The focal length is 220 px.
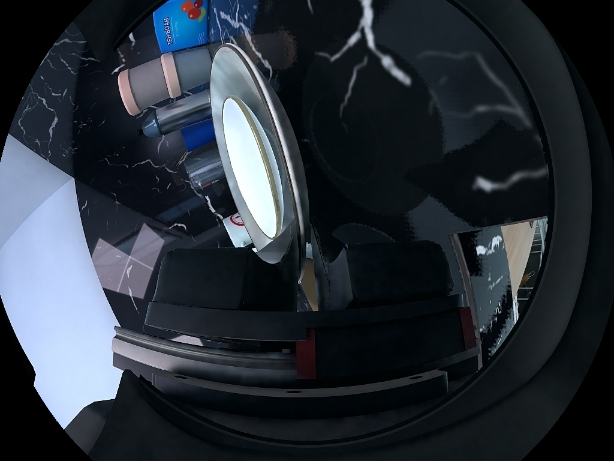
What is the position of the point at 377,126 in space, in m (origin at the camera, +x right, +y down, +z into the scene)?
(0.047, -0.070, 0.129)

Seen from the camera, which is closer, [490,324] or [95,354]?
[490,324]

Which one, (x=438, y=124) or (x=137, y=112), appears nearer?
(x=438, y=124)

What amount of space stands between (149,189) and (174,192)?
9.4 cm

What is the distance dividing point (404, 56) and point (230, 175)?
10.23 inches

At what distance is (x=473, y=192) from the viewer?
0.09 meters

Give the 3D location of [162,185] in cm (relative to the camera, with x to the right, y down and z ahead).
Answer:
(-47.1, -14.6, 58.9)

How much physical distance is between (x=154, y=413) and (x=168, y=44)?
579mm

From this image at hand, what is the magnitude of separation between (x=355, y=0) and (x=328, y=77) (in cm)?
6.8

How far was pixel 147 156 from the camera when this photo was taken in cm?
57.5

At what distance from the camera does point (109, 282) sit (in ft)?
1.60

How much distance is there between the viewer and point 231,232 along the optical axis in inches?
19.60

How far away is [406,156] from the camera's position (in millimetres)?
121

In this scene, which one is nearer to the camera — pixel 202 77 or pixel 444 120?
pixel 444 120

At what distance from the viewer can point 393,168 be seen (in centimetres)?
13.6

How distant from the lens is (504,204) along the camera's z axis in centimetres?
7.6

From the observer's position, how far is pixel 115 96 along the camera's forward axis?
0.35 meters
